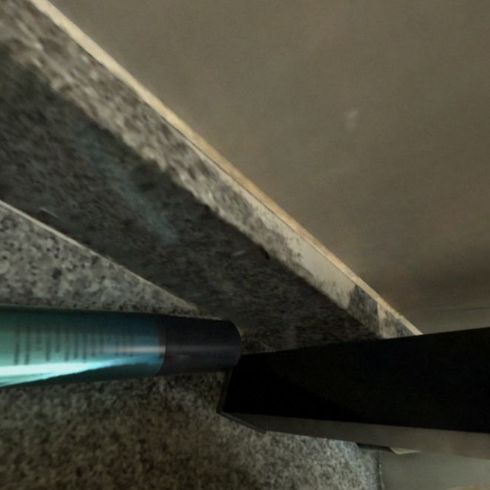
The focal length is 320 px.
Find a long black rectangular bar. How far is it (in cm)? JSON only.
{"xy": [482, 411], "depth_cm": 8.6}
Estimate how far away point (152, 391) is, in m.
0.147
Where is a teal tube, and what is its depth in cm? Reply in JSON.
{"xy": [42, 338], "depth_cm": 9.9}
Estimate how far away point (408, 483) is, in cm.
23.0
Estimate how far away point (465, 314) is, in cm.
15.8
